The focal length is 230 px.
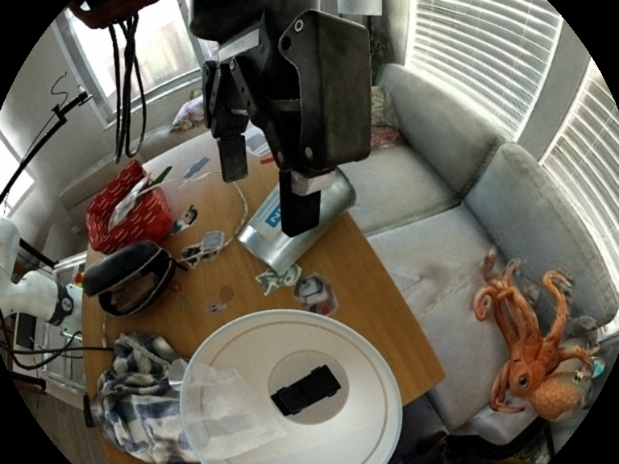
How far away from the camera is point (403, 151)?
1.13 meters

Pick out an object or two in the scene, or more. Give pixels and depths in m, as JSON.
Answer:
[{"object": "black toy lorry", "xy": [322, 384], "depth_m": 0.178}, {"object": "black case", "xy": [141, 250], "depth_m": 0.214}, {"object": "metal spoon", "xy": [176, 373], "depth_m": 0.193}, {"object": "white cable", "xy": [155, 184], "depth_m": 0.240}]

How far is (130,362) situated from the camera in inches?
7.92

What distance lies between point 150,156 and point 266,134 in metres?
1.51

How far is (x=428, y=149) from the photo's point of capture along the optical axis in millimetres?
1044

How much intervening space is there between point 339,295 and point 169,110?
183.7 centimetres

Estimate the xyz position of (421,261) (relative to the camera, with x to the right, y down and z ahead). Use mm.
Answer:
(423, 112, 794)

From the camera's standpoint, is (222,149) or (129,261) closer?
(222,149)

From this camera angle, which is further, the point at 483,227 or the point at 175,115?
the point at 175,115

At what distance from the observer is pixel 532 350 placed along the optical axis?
39.3cm

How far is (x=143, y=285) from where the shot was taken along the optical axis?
23.3cm

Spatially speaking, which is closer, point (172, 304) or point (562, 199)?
point (172, 304)

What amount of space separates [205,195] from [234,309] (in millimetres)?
204

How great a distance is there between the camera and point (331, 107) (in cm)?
6.6

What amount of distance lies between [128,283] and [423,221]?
3.271ft

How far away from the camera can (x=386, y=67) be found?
3.644 ft

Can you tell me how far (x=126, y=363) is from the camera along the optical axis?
0.20m

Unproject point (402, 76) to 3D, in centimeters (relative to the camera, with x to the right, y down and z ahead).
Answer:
(53.4, -89.5, 102.6)
